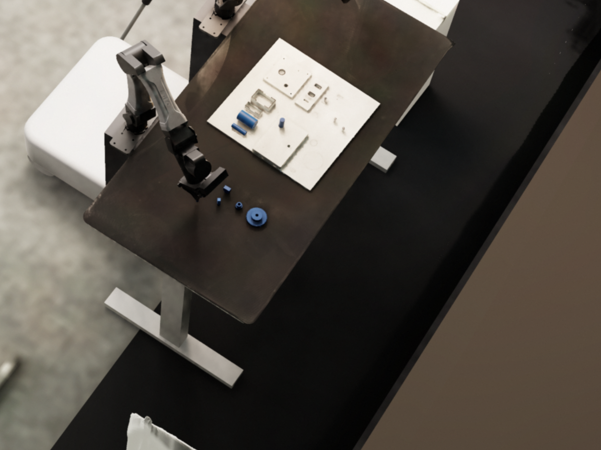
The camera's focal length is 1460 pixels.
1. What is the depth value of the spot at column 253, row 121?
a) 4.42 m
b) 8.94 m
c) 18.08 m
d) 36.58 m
a
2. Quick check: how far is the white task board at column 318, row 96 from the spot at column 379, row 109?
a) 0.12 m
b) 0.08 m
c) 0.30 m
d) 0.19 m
d
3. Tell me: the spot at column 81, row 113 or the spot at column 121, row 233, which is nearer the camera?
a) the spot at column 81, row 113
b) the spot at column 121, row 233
b
